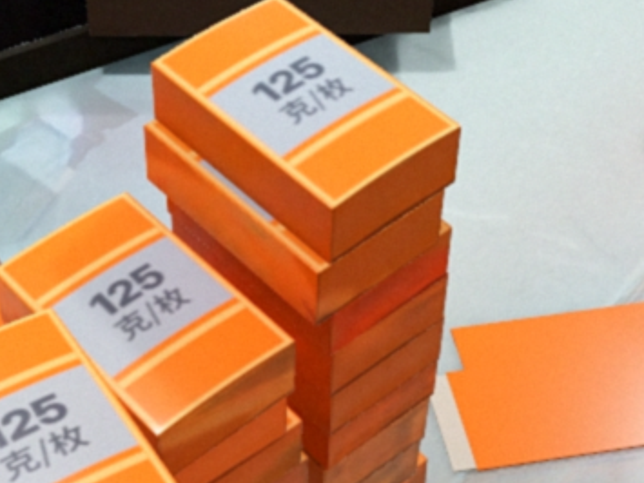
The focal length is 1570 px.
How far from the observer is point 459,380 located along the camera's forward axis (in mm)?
1306

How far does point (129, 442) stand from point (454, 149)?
0.24m

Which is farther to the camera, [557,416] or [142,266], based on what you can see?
[557,416]

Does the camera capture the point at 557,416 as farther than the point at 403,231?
Yes

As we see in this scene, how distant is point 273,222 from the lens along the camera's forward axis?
872 mm

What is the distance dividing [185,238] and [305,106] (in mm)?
174

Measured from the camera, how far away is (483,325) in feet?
4.42

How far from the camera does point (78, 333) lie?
0.87 m

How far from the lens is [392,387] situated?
3.331 feet

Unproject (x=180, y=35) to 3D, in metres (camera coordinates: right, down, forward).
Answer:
(-0.138, -0.200, 1.517)

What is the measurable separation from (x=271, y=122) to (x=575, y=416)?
0.53 meters

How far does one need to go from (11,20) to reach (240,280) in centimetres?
72.8

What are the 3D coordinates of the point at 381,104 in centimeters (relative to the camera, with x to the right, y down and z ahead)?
(3.3, -7.6, 87.1)

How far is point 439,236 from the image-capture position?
36.65 inches

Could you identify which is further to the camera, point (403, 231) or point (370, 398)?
point (370, 398)

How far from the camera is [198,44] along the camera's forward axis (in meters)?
0.90

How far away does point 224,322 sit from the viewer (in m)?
0.88
